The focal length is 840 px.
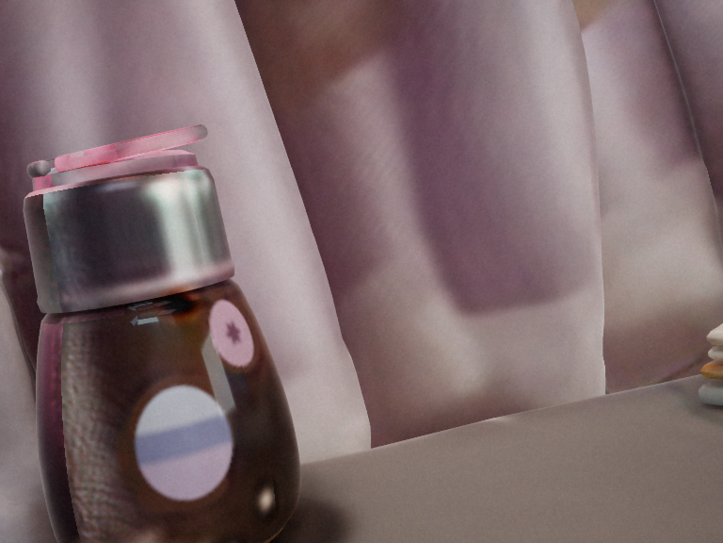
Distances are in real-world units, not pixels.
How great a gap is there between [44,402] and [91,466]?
0.027m

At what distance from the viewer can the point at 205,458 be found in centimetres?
25.0

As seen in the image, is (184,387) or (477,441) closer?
(184,387)

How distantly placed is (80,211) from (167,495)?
0.285 feet

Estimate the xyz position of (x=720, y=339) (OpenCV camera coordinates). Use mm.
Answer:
(140, 27, 329)

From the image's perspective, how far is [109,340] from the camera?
249mm

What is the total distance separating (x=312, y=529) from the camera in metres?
0.285

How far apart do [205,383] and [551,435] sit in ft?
0.507

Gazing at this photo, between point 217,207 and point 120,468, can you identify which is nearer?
point 120,468

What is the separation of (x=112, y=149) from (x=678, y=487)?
0.206m

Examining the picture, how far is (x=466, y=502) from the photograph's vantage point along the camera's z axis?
28.6 cm

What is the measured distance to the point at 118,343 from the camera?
0.814 feet

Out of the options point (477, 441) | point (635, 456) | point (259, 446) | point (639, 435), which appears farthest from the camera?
point (477, 441)

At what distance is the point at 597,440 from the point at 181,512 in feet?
0.536

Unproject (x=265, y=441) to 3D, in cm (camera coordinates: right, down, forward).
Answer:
(-3.0, 5.3, 26.5)

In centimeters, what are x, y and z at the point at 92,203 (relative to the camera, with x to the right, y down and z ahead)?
(-7.9, -2.0, 24.8)

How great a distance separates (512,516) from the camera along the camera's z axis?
0.270 m

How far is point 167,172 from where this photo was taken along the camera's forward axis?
257mm

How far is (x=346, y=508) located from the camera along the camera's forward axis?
0.299 meters

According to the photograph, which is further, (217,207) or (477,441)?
(477,441)

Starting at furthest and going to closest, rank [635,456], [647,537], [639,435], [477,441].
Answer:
[477,441], [639,435], [635,456], [647,537]

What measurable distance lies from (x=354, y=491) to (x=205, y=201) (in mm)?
123

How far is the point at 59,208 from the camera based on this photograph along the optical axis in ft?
0.819
